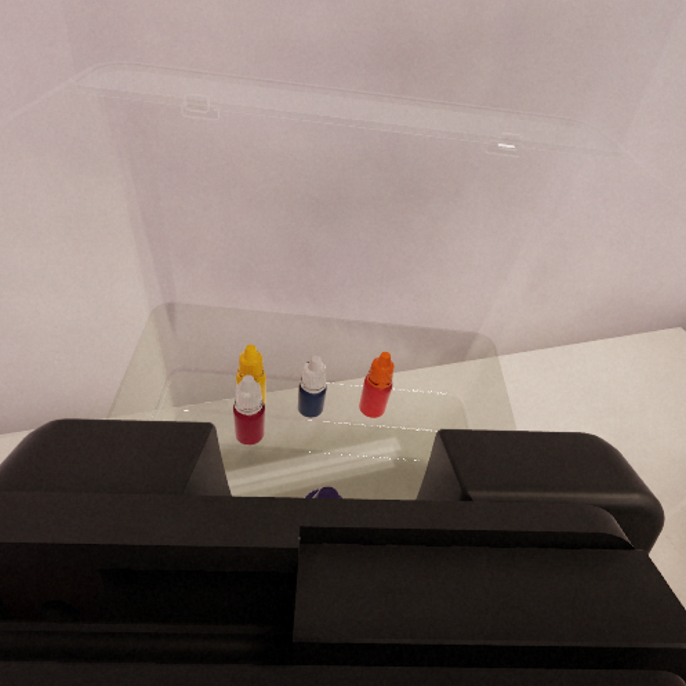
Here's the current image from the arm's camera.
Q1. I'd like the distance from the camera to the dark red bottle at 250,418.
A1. 0.300 m, roughly.

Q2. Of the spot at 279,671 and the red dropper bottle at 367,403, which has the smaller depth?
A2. The closer one is the spot at 279,671.

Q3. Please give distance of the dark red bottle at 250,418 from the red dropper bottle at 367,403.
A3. ~0.089 m

